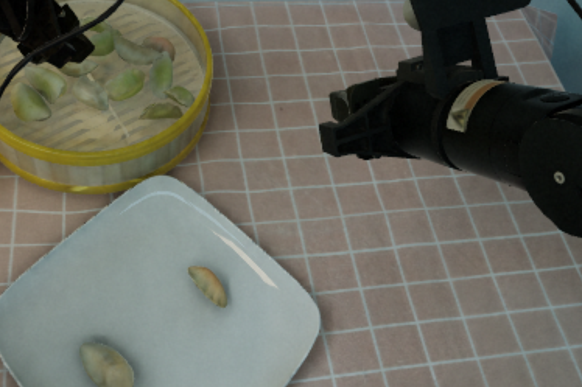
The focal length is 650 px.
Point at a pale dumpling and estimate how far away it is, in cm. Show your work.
Pixel: (213, 289)
Endpoints: (190, 265), (227, 302)
Apparent size = √((227 - 190)² + (302 - 265)²) = 52 px
True size ≈ 4.7 cm
Distance from the camera = focal length · true size / apparent size = 650 · 4.7 / 52 = 58.8 cm
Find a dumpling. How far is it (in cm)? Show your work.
Pixel: (94, 355)
Endpoints: (93, 380), (119, 354)
Apparent size = √((119 - 93)² + (380 - 354)²) = 37 px
True size ≈ 2.9 cm
Distance from the camera = focal length · true size / apparent size = 650 · 2.9 / 37 = 50.9 cm
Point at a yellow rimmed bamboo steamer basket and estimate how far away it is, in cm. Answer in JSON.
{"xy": [19, 153], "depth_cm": 62.9}
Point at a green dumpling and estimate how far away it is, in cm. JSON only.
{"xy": [129, 81], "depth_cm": 69.2}
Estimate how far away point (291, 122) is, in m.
0.749
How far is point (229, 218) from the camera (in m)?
0.667
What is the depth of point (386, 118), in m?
0.432
